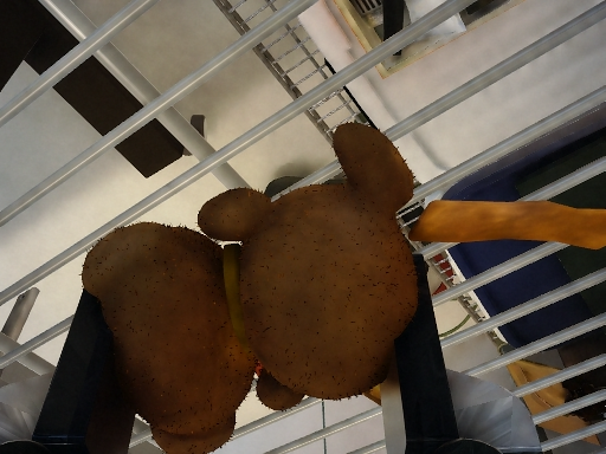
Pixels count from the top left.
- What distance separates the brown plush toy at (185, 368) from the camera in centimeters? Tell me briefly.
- About 9.8 cm.
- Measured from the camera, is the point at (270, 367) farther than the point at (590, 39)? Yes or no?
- no
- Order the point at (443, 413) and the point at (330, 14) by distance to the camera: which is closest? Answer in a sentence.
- The point at (443, 413) is the nearer one.
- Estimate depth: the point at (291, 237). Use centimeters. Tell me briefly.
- Somewhere near 9.5 cm.
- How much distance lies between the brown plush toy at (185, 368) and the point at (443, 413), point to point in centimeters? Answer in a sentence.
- I get 3.9 cm.
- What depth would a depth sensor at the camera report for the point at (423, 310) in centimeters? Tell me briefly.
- About 10.3 cm.
